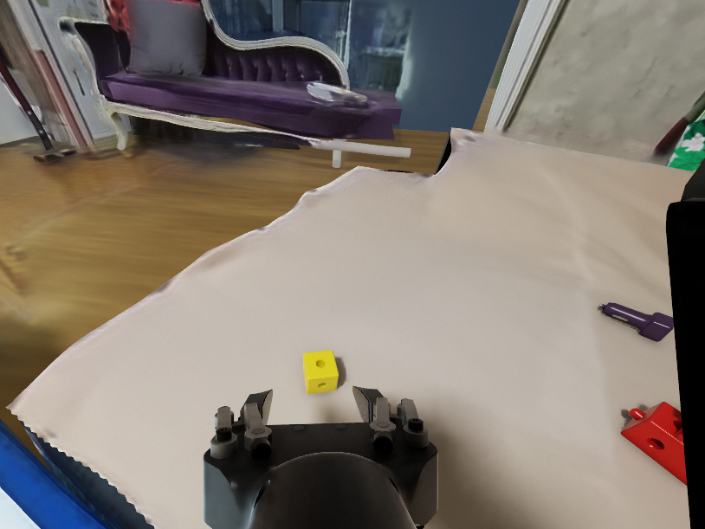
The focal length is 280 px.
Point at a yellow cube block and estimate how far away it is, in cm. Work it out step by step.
Position in the image: (327, 374)
Edges: (318, 351), (323, 392)
Size in the image = √((323 − 318)² + (392 − 351)²) = 41 px
Physical size ≈ 4.6 cm
Distance = focal length × physical size / size in the image = 280 × 4.6 / 41 = 31.4 cm
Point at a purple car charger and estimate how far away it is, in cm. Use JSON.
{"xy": [651, 326], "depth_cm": 34.3}
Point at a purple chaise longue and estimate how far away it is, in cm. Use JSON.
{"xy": [281, 93], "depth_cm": 138.3}
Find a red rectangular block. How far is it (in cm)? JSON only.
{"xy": [656, 430], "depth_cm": 25.0}
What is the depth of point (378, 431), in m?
0.115
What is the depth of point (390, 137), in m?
1.359
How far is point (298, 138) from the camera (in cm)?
132.7
